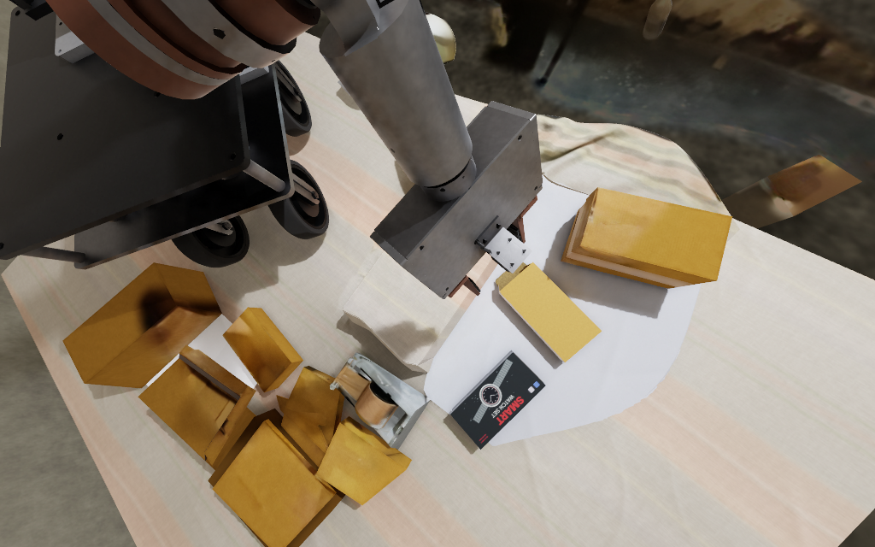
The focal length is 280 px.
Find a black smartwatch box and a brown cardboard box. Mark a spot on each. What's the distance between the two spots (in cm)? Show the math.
Black smartwatch box: at (503, 401), depth ≈ 58.6 cm
Brown cardboard box: at (115, 328), depth ≈ 70.9 cm
Difference across the image ≈ 96.3 cm
Depth difference = 70.9 - 58.6 = 12.3 cm
Distance = sqrt(difference across the image^2 + depth difference^2) = sqrt(96.3^2 + 12.3^2) = 97.1 cm
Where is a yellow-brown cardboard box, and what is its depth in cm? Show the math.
Location: (543, 305)
Edges: (528, 325), (562, 291)
Apparent size = sqrt((562 - 528)^2 + (325 - 291)^2) = 48 px
Real size ≈ 10.4 cm
Distance from the camera = focal length * real size / apparent size = 280 * 10.4 / 48 = 60.7 cm
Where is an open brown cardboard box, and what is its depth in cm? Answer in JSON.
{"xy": [214, 416], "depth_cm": 62.0}
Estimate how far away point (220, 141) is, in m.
0.39
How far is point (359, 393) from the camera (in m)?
0.62
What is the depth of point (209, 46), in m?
0.11
